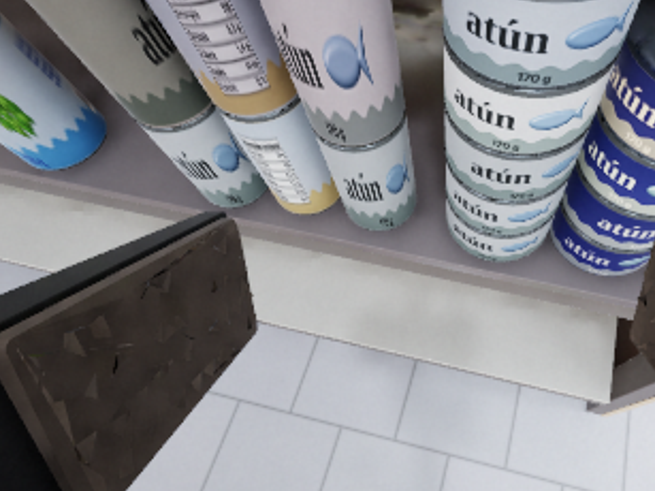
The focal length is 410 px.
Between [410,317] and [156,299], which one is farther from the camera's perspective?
[410,317]

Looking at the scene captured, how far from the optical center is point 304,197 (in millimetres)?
337

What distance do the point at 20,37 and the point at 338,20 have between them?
302mm

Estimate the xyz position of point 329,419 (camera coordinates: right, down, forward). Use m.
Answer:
(0.016, 0.317, 0.717)

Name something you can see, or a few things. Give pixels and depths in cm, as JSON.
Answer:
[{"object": "tall fish tin", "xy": [329, 58], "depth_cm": 20.9}]

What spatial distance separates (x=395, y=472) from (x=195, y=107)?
60.6 cm

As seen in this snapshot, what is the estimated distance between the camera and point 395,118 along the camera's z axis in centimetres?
24.9

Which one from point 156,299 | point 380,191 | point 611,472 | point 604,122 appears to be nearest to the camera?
point 156,299

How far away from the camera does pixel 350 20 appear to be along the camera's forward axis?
195 millimetres

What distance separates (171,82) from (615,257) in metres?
0.295

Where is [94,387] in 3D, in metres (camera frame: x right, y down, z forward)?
(-0.024, 0.017, 0.053)

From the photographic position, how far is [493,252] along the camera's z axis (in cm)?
27.8

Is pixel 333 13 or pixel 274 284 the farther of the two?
pixel 274 284

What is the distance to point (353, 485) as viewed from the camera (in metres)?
0.648

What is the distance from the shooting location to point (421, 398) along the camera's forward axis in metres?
0.684

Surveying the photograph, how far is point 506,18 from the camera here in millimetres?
147

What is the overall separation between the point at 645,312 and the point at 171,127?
0.977 ft

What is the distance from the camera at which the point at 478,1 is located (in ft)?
0.499
